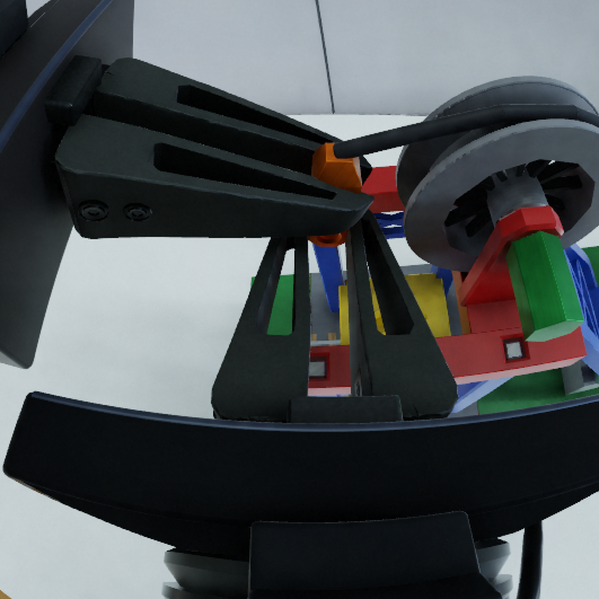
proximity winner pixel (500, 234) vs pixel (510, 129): pixel (510, 129)
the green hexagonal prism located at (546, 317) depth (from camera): 3.1 inches
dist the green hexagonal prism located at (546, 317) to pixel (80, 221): 4.3 inches
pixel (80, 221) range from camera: 3.2 inches
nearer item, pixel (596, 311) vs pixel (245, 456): pixel (245, 456)
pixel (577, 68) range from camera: 11.4 inches
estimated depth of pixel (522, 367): 4.5 inches
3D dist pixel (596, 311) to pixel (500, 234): 6.8 inches
